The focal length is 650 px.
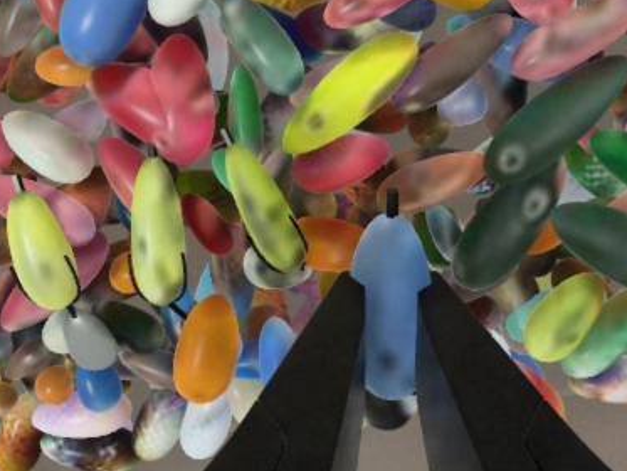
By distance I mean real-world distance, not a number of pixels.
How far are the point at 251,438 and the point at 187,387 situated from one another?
0.309 ft

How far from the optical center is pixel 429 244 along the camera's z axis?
0.596 ft

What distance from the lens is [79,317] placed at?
174 mm

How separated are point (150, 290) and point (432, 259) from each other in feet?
0.252

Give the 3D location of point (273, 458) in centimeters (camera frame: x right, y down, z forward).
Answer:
(-0.4, 2.3, 7.1)

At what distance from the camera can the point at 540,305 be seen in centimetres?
17.0

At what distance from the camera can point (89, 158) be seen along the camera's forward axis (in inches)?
6.23

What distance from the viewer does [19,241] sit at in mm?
159

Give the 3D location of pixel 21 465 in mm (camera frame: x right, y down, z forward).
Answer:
(-87, 68, 209)

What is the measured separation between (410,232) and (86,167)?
0.091m

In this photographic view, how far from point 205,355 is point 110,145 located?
0.055m

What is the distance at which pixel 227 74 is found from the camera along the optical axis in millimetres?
195

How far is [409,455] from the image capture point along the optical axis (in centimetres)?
19.7

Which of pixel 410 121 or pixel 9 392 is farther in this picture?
pixel 9 392

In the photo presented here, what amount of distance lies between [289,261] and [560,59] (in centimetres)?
8.0

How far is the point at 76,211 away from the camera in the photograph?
164 mm

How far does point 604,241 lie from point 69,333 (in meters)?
0.135

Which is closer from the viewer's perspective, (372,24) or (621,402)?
(372,24)

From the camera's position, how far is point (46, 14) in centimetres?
14.9

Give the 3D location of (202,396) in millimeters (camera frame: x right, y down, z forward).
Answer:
(-27, 39, 165)
